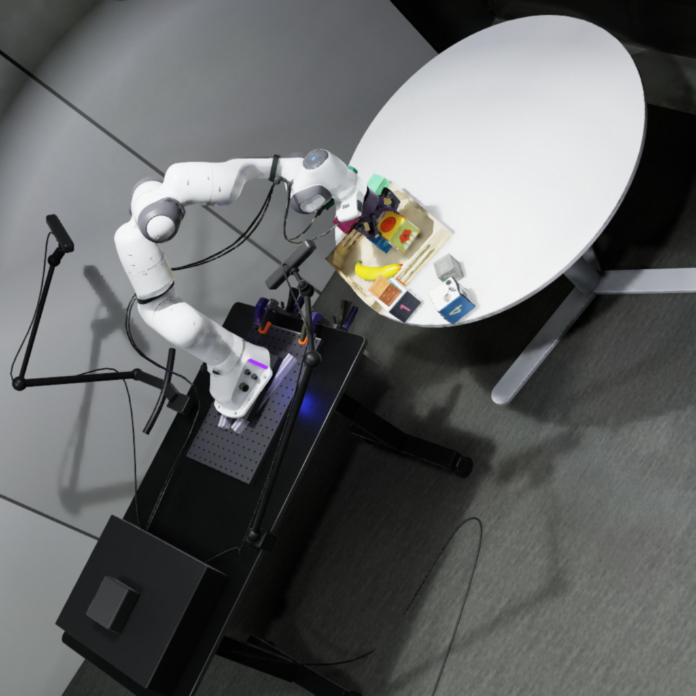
pixel (x=104, y=3) depth (from camera) (m)	3.76
farthest of the grey block at pixel (x=450, y=264) and pixel (x=472, y=24)	pixel (x=472, y=24)
nearer to lens (the black white block at pixel (x=402, y=303) / pixel (x=529, y=301))	black white block at pixel (x=402, y=303)
the black white block at pixel (x=402, y=303) → the grey block at pixel (x=450, y=264) length (m)	0.17
camera-to-pixel (x=289, y=228) distance (m)	4.49
far object pixel (x=472, y=235) vs pixel (x=91, y=162)	pixel (x=91, y=162)
